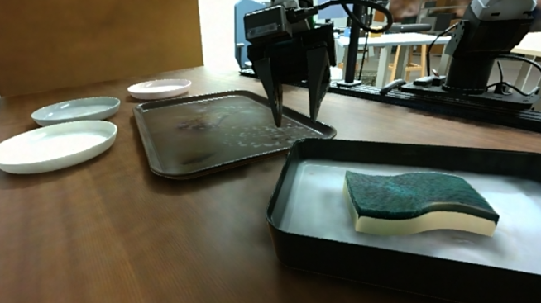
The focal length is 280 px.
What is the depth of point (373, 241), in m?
0.23
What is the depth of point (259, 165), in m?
0.39
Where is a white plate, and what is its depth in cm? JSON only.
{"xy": [173, 87], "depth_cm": 88.3}
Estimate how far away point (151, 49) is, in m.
1.16
